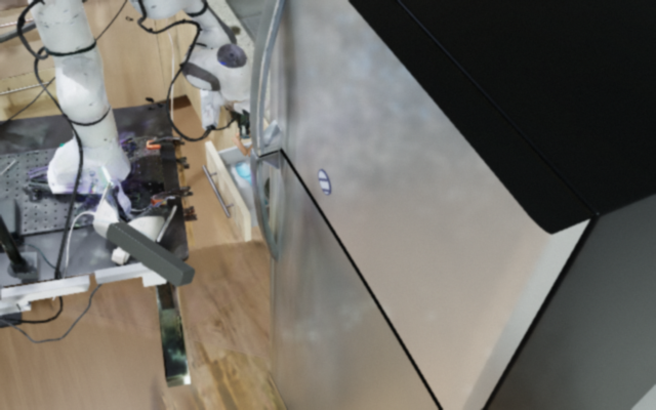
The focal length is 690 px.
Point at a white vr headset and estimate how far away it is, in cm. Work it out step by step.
Position in the image: (111, 210)
Opposite edges: (98, 205), (167, 225)
Span in the image = √((167 - 98)² + (225 - 205)²) = 72 px
Real span ≈ 18.7 cm
Distance from the camera = focal length × real span / span in the image = 690 × 18.7 / 72 = 179.2 cm
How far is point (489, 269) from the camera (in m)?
0.846
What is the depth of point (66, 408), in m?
2.276
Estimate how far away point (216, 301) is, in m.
2.577
